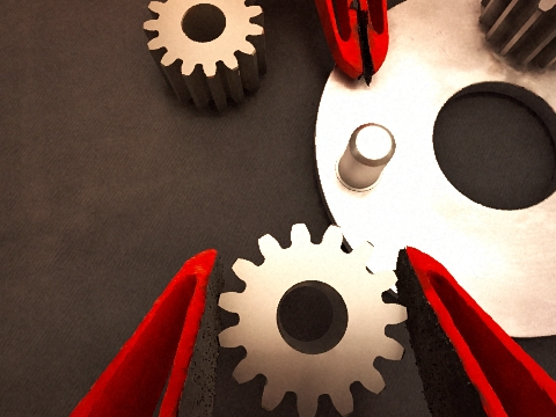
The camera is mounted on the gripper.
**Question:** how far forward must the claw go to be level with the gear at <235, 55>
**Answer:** ~7.0 cm.

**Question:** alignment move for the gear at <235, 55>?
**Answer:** Left 2.3 cm; up 4.2 cm.

